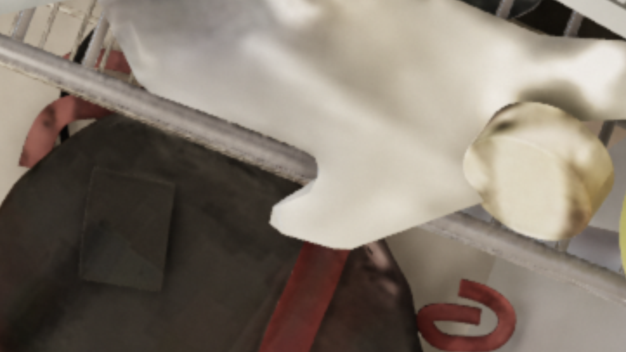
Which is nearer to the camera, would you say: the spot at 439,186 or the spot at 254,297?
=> the spot at 439,186
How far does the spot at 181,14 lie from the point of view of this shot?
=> 0.406 metres
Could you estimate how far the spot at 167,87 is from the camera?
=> 0.408 metres
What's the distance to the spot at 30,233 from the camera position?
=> 1.015 metres
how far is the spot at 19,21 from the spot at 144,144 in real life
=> 0.604 metres
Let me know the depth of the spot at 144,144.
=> 1.018 metres
